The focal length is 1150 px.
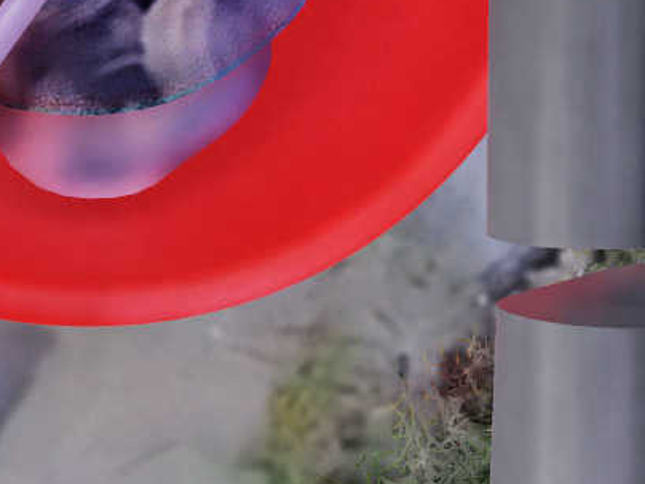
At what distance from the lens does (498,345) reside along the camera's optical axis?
0.276 ft

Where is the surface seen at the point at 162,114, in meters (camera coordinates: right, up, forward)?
(-0.067, 0.054, 0.478)

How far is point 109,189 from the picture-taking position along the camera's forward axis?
427 millimetres

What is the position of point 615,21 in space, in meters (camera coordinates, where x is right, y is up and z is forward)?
(0.020, 0.015, 0.077)

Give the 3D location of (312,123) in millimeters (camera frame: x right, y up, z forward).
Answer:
(-4, 49, 469)

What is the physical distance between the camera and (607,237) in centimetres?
7.9

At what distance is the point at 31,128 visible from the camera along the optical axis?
45.7cm

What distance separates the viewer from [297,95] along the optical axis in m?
0.49

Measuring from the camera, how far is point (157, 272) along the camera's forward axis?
38.7 centimetres

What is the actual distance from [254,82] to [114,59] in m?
0.06

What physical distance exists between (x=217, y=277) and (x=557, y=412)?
0.31m

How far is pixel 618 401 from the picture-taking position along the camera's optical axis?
0.08 meters

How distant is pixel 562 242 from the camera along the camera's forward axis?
80 millimetres

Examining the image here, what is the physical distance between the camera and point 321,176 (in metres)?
0.43
